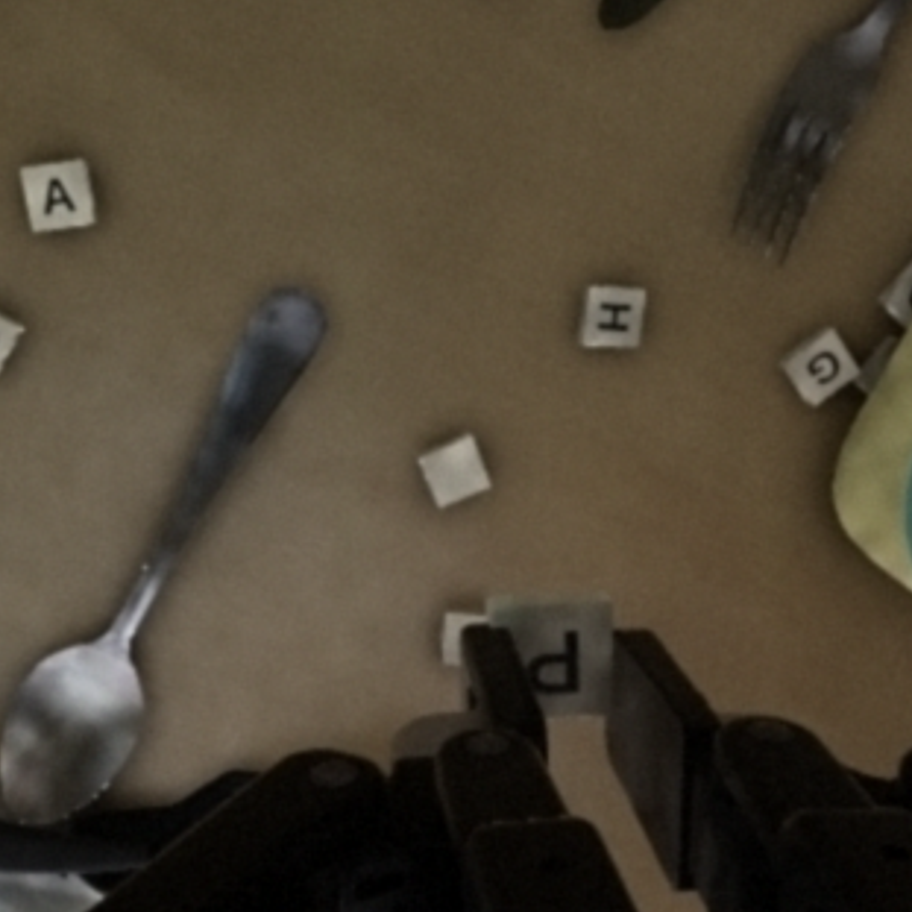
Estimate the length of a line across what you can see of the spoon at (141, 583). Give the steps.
Physical span ≈ 19.6 cm
Edge pixels: (23, 821), (290, 287)
Apparent span = √((290 - 23)² + (821 - 287)²) = 597 px
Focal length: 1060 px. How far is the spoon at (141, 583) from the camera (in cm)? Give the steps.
Distance = focal length · physical span / apparent span = 1060 · 19.6 / 597 = 34.8 cm
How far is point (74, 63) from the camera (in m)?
0.314
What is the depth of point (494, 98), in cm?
32.8
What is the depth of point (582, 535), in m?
0.363
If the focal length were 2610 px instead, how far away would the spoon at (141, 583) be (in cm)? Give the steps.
Distance = focal length · physical span / apparent span = 2610 · 19.6 / 597 = 85.7 cm
